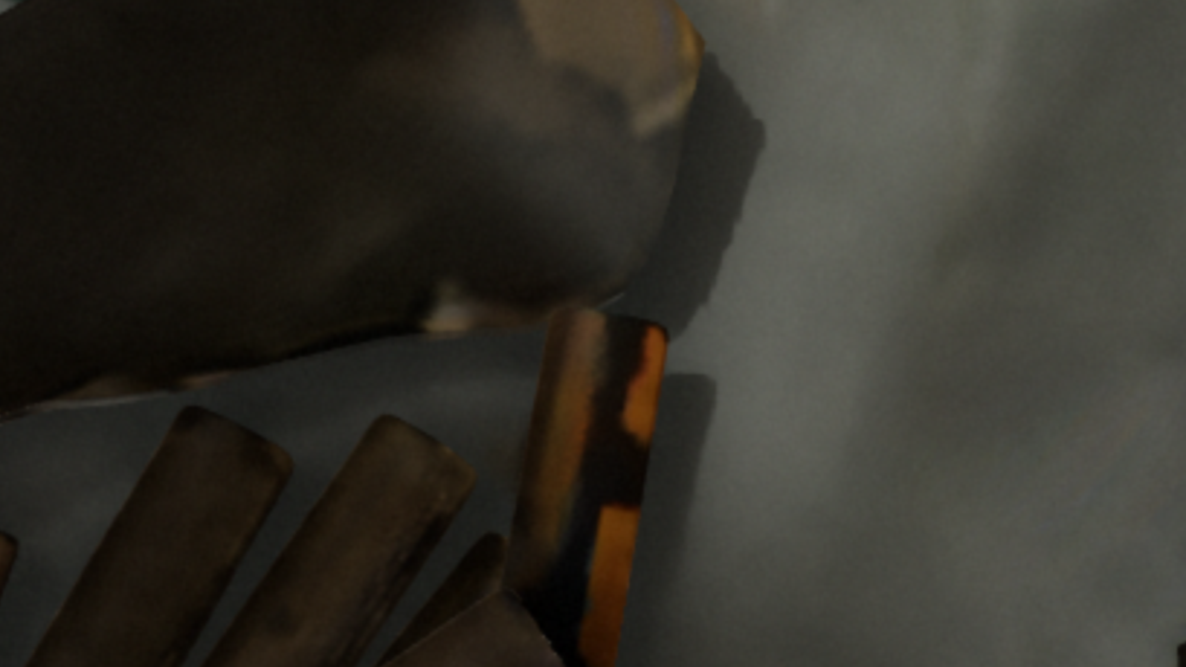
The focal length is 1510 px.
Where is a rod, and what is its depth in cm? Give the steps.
Position in the image: (587, 601)
Edges: (519, 489), (640, 510)
Apparent size = √((640 − 519)² + (510 − 489)²) = 123 px
Real size ≈ 1.6 cm
Depth = focal length × real size ÷ apparent size = 1510 × 1.6 ÷ 123 = 19.6 cm
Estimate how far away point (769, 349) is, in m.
0.223
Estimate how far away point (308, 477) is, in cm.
21.5
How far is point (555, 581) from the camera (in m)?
0.199
